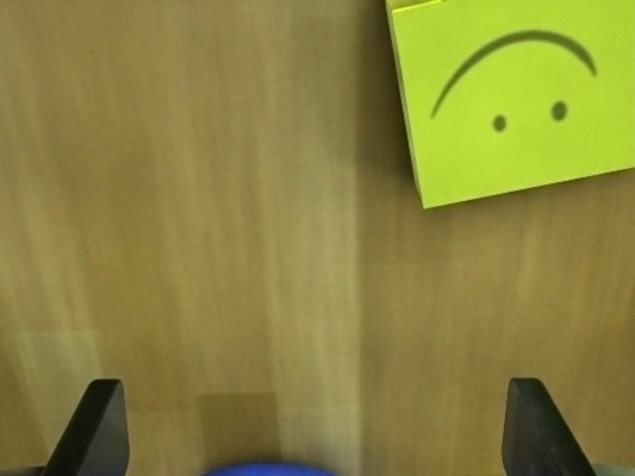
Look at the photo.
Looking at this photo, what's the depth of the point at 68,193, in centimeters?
19.1

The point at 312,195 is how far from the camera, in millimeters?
193

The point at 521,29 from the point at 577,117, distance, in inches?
1.0

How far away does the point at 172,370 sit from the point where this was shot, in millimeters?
221

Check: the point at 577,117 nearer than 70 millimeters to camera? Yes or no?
No

